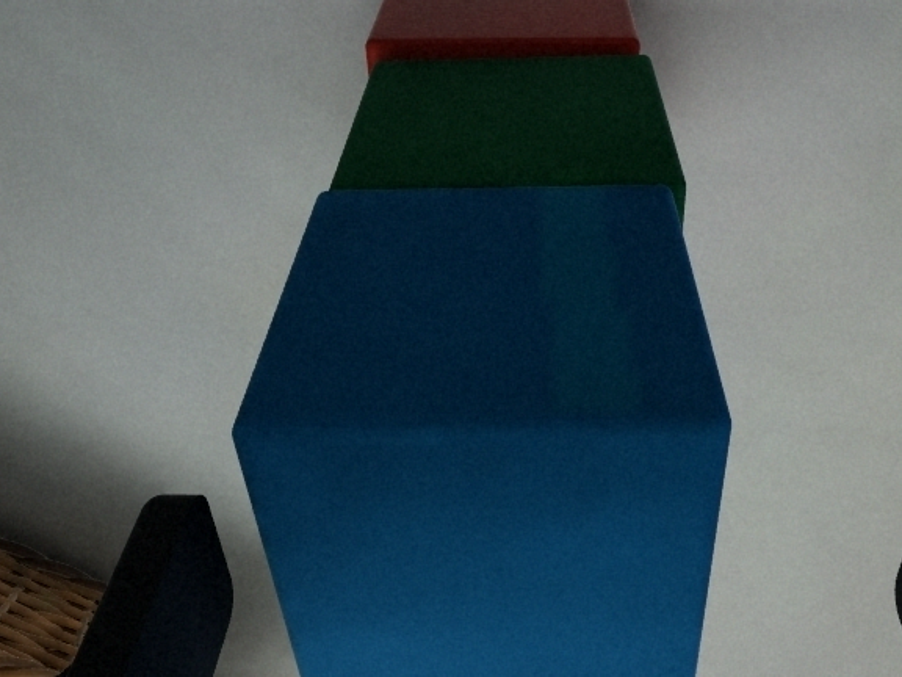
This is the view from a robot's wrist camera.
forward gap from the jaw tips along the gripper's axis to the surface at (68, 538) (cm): 12.1
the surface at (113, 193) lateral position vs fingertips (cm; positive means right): -11.2
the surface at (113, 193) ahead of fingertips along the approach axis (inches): 4.8
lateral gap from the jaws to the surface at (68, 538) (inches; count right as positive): -6.4
